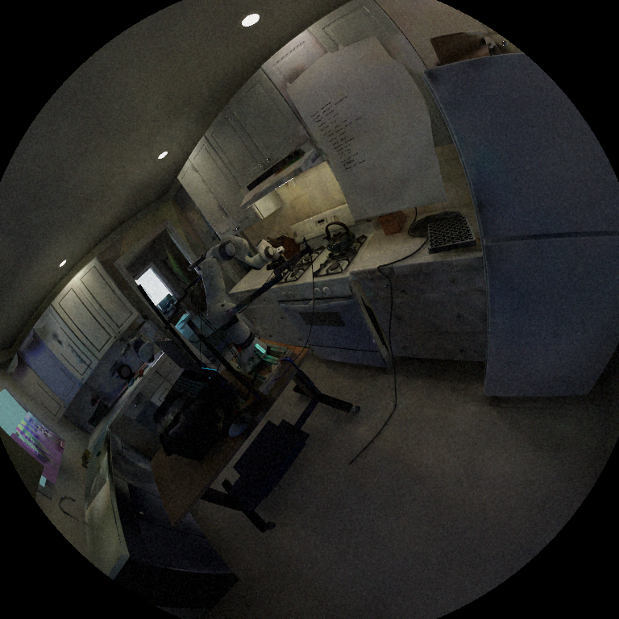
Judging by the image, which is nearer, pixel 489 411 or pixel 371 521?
pixel 371 521

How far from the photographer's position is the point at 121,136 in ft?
2.525

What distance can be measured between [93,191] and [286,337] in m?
2.261

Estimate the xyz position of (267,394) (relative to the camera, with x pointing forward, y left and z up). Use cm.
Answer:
(107.9, 21.0, -42.2)

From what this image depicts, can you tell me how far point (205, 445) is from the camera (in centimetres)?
92.4

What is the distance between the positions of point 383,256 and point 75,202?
2.151 metres

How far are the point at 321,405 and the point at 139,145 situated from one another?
2.489m

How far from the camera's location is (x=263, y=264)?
1.521 metres

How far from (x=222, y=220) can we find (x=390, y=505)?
103.58 inches

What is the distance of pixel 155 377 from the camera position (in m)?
2.029

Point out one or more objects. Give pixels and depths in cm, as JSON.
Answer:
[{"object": "laptop", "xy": [184, 388], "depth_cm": 105.1}, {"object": "cabinet door", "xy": [278, 139], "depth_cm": 116.0}, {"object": "oven door", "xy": [336, 329], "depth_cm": 165.1}]

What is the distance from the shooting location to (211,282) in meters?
1.093

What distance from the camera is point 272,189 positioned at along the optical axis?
1.293 metres

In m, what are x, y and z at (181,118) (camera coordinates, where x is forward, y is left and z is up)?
(1.083, 0.933, 1.398)

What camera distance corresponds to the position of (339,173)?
1131 mm

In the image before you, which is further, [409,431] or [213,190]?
[213,190]

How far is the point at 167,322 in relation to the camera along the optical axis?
119.9 centimetres

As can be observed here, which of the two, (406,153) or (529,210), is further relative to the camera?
(406,153)
